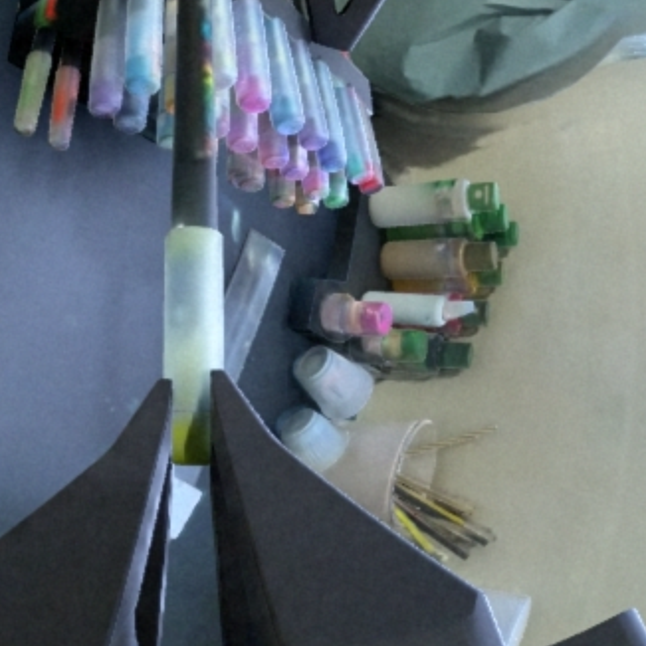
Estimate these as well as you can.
<question>Camera-to-paint bottle at pixel [440, 310] range? (in millimeters)</question>
<answer>430 mm</answer>
<question>How much further from the lens than the paint marker at pixel [195, 209] is the spot at pixel [466, 532]? (in millimeters)</question>
<answer>314 mm</answer>
<question>How far from the camera would you say the spot at pixel [526, 266] is? (in millimeters)</question>
<answer>490 mm</answer>
<question>Quick sanity check: the spot at pixel [470, 151] more than 1000 mm out from the camera?</question>
<answer>Nope</answer>
<question>At what distance from the camera does the spot at pixel [579, 306] appear? (in millimeters)</question>
<answer>452 mm</answer>
<question>The spot at pixel [113, 472]: more than 28 mm from the lens or not?</question>
<answer>Yep</answer>
